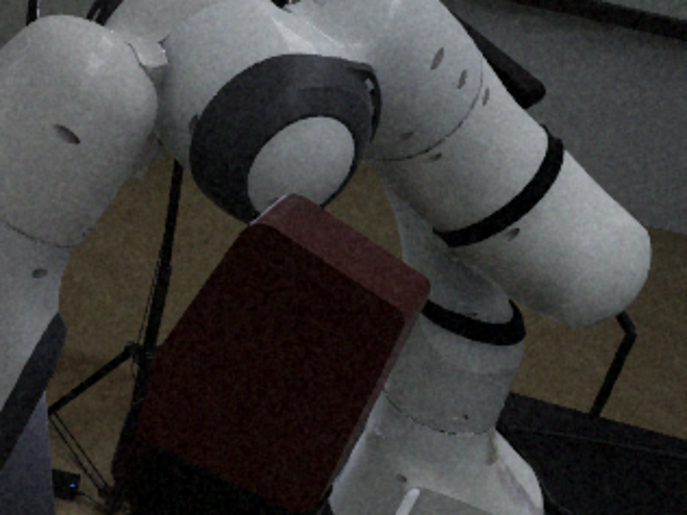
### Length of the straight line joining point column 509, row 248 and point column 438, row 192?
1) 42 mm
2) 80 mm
2

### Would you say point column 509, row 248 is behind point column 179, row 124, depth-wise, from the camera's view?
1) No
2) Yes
2

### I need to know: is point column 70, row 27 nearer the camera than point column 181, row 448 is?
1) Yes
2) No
2

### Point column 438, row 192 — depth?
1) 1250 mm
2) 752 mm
2

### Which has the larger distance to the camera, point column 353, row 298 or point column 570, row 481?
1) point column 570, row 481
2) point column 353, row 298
1

